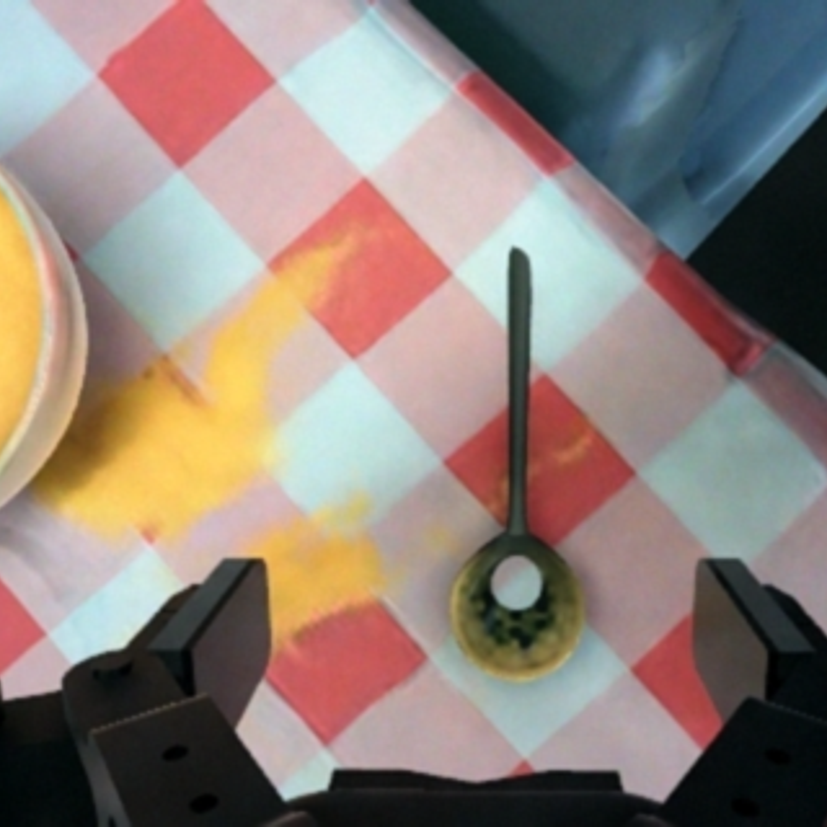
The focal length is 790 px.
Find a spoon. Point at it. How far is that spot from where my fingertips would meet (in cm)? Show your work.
Where the fingertips would meet: pixel (480, 597), depth ≈ 15.2 cm
Spoon: pixel (541, 634), depth ≈ 22.7 cm
Forward = object depth - fingertip depth = 22.7 - 15.2 = 7.5 cm
Right of the fingertips ≈ 1.9 cm
Down from the fingertips ≈ 2.8 cm
Distance = √(forward² + right² + down²) = √(7.5² + 1.9² + 2.8²) = 8.2 cm
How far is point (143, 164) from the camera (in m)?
0.244
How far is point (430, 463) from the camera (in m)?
0.234
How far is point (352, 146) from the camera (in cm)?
24.2
